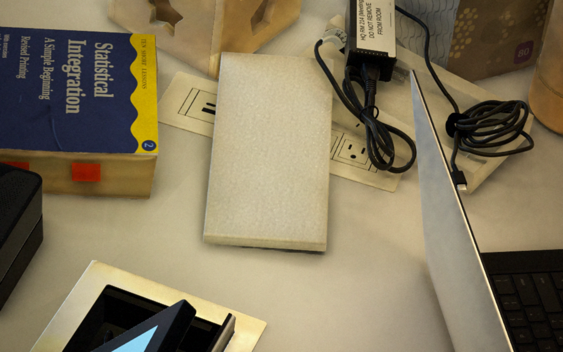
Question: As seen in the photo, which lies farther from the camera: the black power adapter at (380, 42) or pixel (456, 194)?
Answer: black power adapter at (380, 42)

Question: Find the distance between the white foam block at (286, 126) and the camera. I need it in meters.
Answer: 1.68

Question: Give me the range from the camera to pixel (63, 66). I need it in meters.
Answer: 1.69

